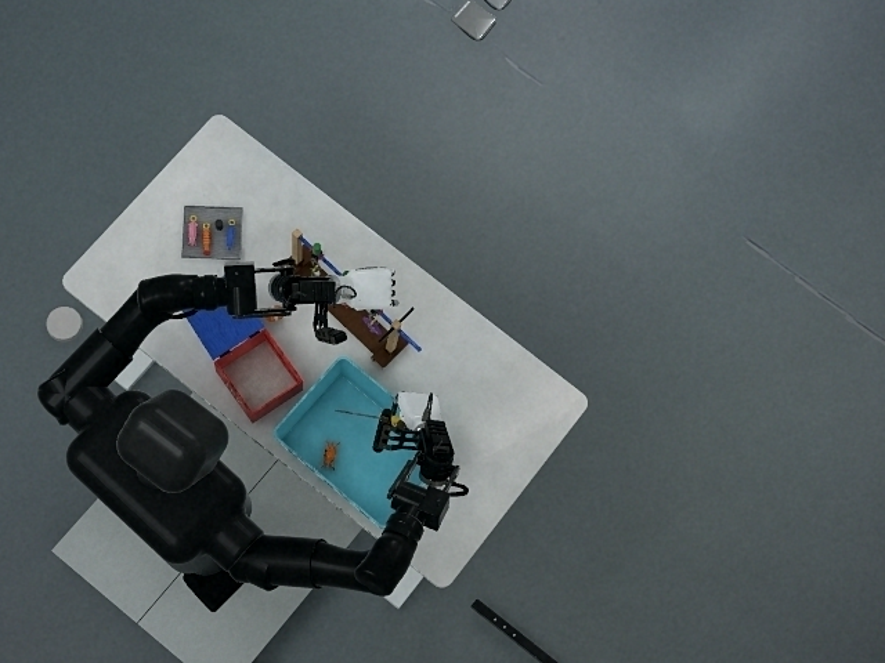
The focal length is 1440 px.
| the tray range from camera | 3.2 metres |
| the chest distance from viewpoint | 3.1 metres |
